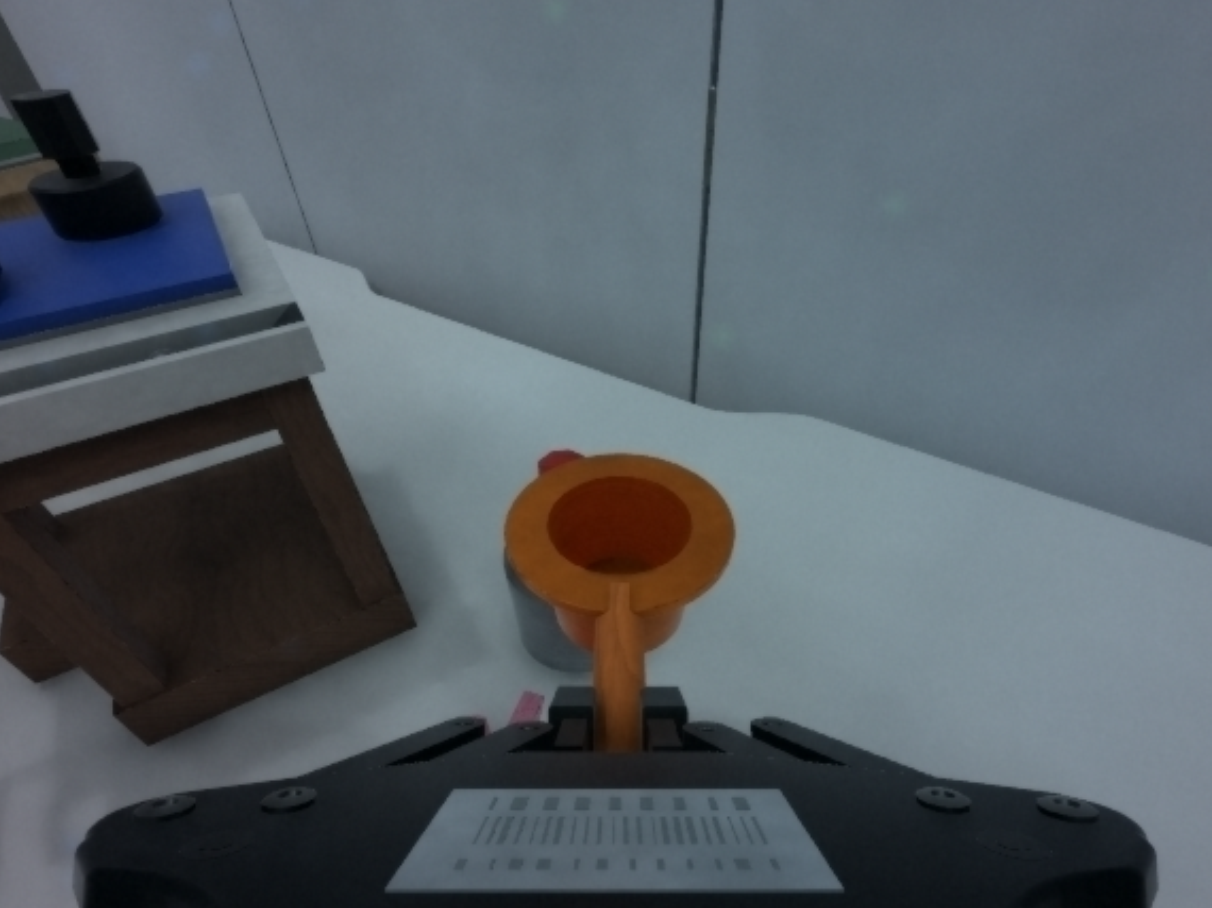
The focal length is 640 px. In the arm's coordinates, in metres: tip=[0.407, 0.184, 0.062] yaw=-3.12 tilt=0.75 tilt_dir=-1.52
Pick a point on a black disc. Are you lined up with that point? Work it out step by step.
Black disc: at (88, 183)
Going straight down, the gripper lands at: (628, 897)
Gap right in the image ~ -0.164 m
Gap up in the image ~ 0.151 m
Image right, in the arm's axes = (cos(yaw), sin(yaw)) = (cos(-3.12), sin(-3.12)) = (-1.000, -0.022)
Image up, in the arm's axes = (-sin(yaw), cos(yaw)) = (0.022, -1.000)
Move = gap right * image right + gap up * image up = -0.164 * (-1.000, -0.022) + 0.151 * (0.022, -1.000) = (0.167, -0.147) m
New position = tip + move = (0.407, 0.184) + (0.167, -0.147) = (0.574, 0.037) m
Distance to move = sqrt(0.167**2 + (-0.147)**2) = 0.222 m
Lined up (within 0.02 m)? 0.222 >= 0.02, so no
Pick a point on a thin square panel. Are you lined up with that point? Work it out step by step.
Thin square panel: at (32, 311)
Going straight down, the gripper lands at: (628, 897)
Gap right in the image ~ -0.155 m
Gap up in the image ~ 0.096 m
Image right, in the arm's axes = (cos(yaw), sin(yaw)) = (cos(-3.12), sin(-3.12)) = (-1.000, -0.022)
Image up, in the arm's axes = (-sin(yaw), cos(yaw)) = (0.022, -1.000)
Move = gap right * image right + gap up * image up = -0.155 * (-1.000, -0.022) + 0.096 * (0.022, -1.000) = (0.157, -0.093) m
New position = tip + move = (0.407, 0.184) + (0.157, -0.093) = (0.564, 0.091) m
Distance to move = sqrt(0.157**2 + (-0.093)**2) = 0.182 m
Lined up (within 0.02 m)? 0.182 >= 0.02, so no
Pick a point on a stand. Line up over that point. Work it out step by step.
Stand: at (254, 568)
Going straight down, the gripper lands at: (628, 897)
Gap right in the image ~ -0.157 m
Gap up in the image ~ 0.114 m
Image right, in the arm's axes = (cos(yaw), sin(yaw)) = (cos(-3.12), sin(-3.12)) = (-1.000, -0.022)
Image up, in the arm's axes = (-sin(yaw), cos(yaw)) = (0.022, -1.000)
Move = gap right * image right + gap up * image up = -0.157 * (-1.000, -0.022) + 0.114 * (0.022, -1.000) = (0.160, -0.111) m
New position = tip + move = (0.407, 0.184) + (0.160, -0.111) = (0.567, 0.073) m
Distance to move = sqrt(0.160**2 + (-0.111)**2) = 0.195 m
Lined up already (within 0.02 m)? 0.195 >= 0.02, so no
